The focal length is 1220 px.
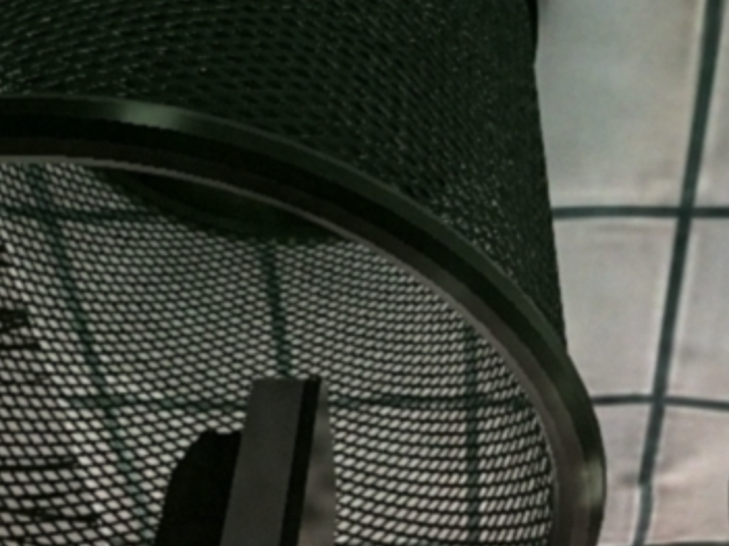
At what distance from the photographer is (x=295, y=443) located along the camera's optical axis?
0.112 meters

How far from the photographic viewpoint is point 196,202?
0.216m

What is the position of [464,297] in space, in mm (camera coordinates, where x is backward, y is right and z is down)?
(-97, 8, 2)

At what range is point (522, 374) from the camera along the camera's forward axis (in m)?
0.102

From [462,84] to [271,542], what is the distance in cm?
4.9

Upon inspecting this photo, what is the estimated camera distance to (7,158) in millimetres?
92

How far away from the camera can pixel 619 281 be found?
225mm

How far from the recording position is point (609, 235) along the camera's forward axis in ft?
0.716

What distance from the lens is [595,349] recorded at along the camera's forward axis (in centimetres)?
23.6

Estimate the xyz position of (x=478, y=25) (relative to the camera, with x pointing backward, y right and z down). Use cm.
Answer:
(-13.8, 1.3, -2.8)

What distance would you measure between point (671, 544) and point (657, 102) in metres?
0.118

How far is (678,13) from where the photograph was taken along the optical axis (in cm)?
19.0

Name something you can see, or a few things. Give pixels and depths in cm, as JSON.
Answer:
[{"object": "black mesh pen holder", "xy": [298, 86], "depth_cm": 20.0}]
